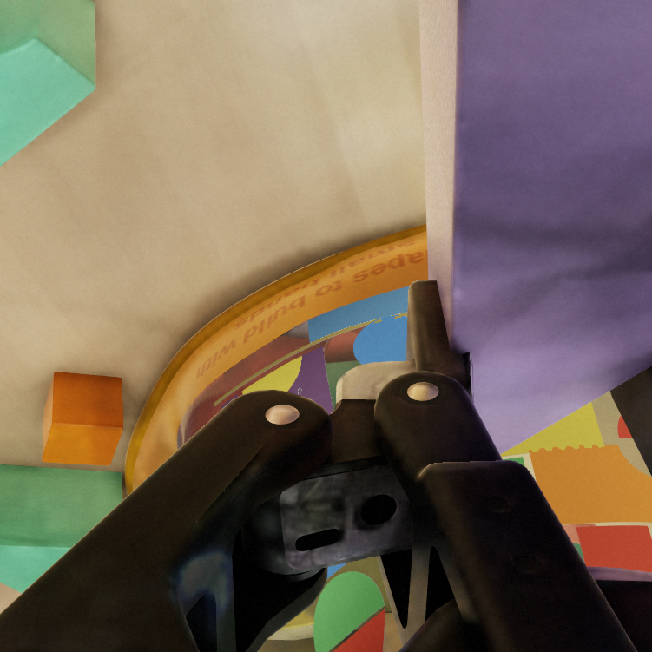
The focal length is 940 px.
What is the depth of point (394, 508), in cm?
12.2
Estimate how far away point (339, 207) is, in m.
0.306
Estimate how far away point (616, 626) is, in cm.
8.0
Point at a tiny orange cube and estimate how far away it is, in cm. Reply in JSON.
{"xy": [87, 410], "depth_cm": 33.6}
